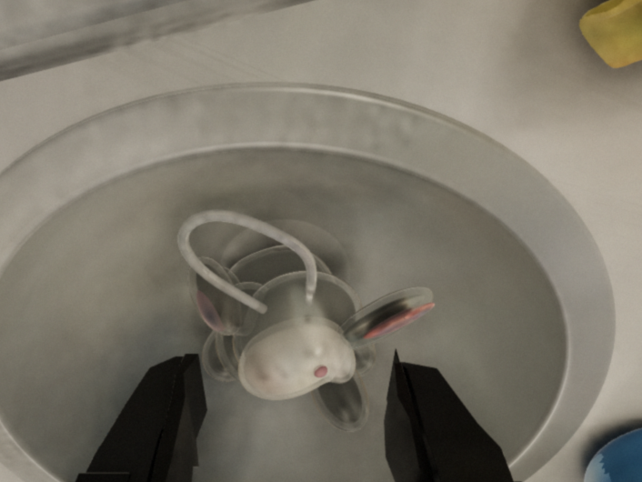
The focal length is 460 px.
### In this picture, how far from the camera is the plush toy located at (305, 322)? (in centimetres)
Approximately 11.6 centimetres.

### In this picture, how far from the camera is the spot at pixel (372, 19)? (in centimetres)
Approximately 6.9 centimetres.

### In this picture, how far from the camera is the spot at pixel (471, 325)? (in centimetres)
Approximately 14.7 centimetres.

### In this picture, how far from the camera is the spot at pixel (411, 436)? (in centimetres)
Approximately 10.1 centimetres.

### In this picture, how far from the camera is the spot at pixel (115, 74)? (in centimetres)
Approximately 7.0 centimetres.

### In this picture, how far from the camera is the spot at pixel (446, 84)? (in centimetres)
Approximately 7.5 centimetres.

